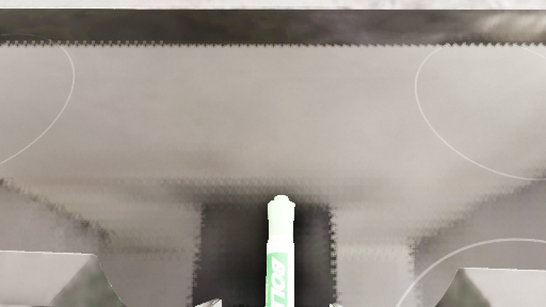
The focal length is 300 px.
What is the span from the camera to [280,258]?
0.189 metres

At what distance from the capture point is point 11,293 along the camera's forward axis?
4.4 cm

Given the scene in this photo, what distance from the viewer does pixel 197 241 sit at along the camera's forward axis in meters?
0.213

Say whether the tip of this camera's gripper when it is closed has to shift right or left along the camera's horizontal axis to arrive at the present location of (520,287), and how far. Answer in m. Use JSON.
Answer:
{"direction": "right", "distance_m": 0.037}

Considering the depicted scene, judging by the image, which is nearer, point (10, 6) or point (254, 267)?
point (254, 267)

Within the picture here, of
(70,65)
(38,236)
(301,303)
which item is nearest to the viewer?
(301,303)

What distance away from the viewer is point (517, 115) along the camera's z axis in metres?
0.258

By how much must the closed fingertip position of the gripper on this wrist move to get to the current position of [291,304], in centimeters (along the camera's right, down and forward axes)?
(1.0, 1.2, 2.9)

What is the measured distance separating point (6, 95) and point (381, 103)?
1.113 ft

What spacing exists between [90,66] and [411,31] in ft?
1.051

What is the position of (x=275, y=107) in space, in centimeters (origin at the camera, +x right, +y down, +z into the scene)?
(0.2, -4.1, 26.7)

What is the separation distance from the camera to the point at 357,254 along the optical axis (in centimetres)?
20.7

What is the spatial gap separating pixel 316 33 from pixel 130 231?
24.8cm

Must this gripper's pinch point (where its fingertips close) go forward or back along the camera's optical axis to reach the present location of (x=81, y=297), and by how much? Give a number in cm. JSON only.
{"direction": "back", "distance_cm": 10.1}

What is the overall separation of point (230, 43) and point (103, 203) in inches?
7.38

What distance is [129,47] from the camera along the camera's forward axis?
1.001ft

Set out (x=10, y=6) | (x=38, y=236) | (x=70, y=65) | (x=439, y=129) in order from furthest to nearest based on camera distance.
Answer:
(x=10, y=6)
(x=70, y=65)
(x=439, y=129)
(x=38, y=236)

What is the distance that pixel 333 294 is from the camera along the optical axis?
0.195 metres

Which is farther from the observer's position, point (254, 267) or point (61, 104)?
point (61, 104)

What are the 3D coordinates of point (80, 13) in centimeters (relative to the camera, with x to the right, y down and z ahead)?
(-21.0, -15.3, 33.1)

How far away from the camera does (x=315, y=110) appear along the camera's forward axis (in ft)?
0.867

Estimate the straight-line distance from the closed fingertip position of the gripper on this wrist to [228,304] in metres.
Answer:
0.055

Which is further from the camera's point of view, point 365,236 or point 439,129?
point 439,129

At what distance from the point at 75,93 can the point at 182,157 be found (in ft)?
0.419

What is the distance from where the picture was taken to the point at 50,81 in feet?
0.936

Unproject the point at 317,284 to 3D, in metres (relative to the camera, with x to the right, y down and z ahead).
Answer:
(0.029, 0.085, 0.198)

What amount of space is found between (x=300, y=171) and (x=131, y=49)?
0.694 ft
